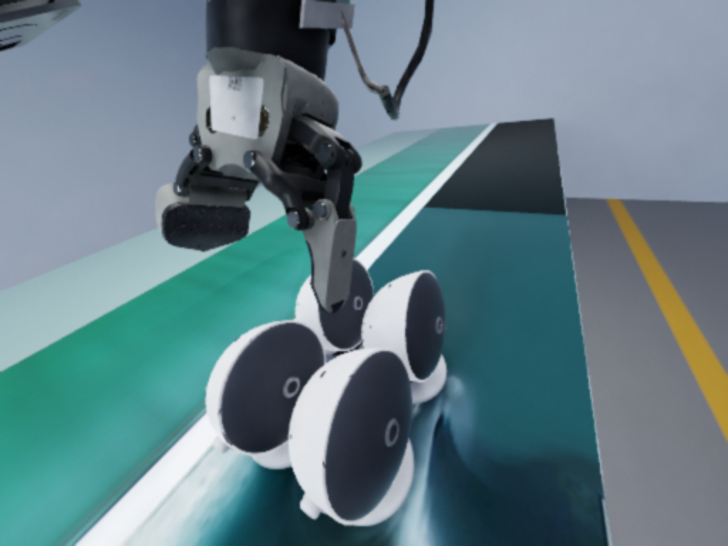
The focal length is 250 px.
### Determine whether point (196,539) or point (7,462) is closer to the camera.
Point (196,539), it seems.

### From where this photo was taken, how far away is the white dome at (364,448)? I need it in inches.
Roughly 6.3 in.

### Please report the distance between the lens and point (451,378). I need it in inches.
Close to 12.2 in.

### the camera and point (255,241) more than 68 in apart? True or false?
False.

